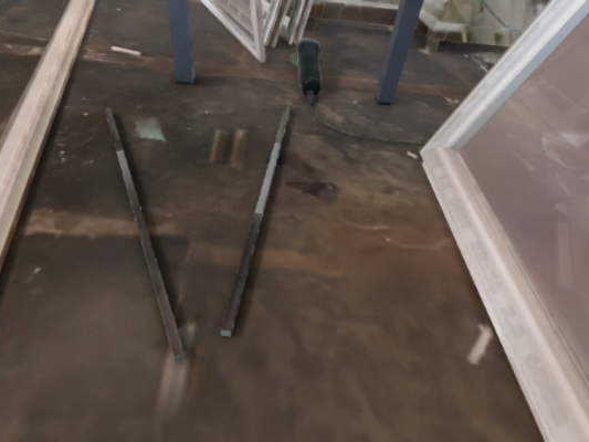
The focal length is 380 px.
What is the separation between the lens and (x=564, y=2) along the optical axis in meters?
0.593

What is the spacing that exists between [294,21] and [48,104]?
2.592 feet

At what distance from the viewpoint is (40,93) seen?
841mm

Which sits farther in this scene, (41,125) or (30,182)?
(41,125)

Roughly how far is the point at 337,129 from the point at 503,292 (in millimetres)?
542

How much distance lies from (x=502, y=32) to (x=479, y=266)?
4.054 feet

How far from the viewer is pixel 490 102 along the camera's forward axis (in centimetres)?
68.7

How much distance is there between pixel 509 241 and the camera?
57.7 centimetres

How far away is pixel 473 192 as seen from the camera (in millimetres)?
651

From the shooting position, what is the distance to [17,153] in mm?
695

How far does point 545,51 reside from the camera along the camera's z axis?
2.037 ft

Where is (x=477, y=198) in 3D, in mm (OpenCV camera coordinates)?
(316, -39, 639)

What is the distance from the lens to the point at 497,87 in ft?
2.209

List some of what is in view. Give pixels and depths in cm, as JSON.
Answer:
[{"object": "dark grey strip", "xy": [263, 198], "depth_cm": 69.0}]

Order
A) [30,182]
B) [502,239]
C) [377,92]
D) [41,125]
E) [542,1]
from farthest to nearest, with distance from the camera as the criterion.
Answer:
1. [542,1]
2. [377,92]
3. [41,125]
4. [30,182]
5. [502,239]

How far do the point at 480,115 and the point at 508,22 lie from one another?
3.217 feet

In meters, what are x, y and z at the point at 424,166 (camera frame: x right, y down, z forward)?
(0.287, -0.120, 0.823)
